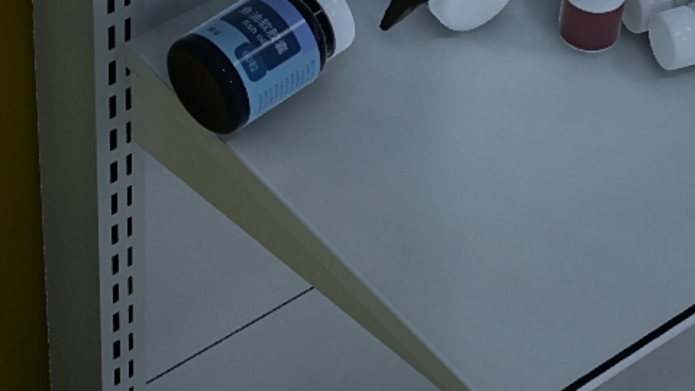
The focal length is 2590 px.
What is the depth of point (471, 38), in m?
1.302
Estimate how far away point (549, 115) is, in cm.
126.9
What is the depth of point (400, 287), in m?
1.186
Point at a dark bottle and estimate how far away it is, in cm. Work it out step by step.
Location: (251, 54)
Edge pixels: (181, 102), (322, 10)
Size in pixels = sqrt((322 - 181)**2 + (102 - 10)**2) = 168 px
Physical size ~ 8.1 cm
Distance from the camera = focal length * physical size / size in pixels = 2590 * 8.1 / 168 = 124.9 cm
